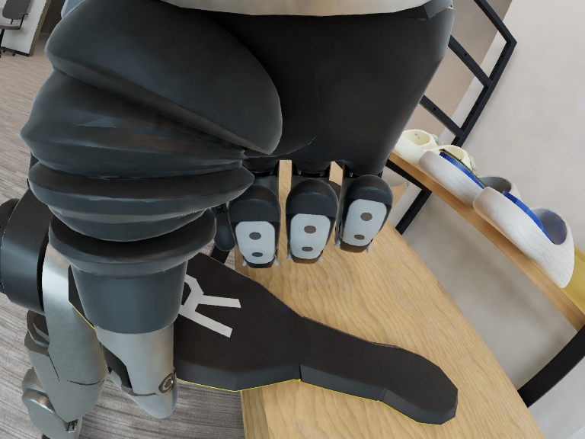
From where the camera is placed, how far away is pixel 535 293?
0.392m

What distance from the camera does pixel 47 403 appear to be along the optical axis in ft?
0.746

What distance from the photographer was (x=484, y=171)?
591mm

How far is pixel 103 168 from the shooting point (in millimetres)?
26

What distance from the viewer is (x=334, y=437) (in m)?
0.081

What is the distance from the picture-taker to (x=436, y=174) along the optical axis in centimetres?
31.1

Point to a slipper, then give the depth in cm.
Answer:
(489, 201), 22.9 cm

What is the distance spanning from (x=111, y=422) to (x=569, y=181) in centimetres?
124.0

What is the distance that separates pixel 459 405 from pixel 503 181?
1.248ft

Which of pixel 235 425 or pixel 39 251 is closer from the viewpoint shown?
pixel 39 251

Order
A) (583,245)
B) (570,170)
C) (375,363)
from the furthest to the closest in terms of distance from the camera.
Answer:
1. (570,170)
2. (583,245)
3. (375,363)

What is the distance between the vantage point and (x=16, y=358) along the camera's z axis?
44.5 cm

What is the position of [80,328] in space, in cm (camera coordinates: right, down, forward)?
(-16.9, 8.7, 16.7)

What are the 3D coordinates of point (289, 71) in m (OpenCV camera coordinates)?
(0.000, -0.020, 0.033)

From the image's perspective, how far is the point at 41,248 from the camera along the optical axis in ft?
0.470

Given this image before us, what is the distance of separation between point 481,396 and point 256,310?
0.169 m

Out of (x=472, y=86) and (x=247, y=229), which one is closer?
(x=247, y=229)

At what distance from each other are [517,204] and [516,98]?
0.573m
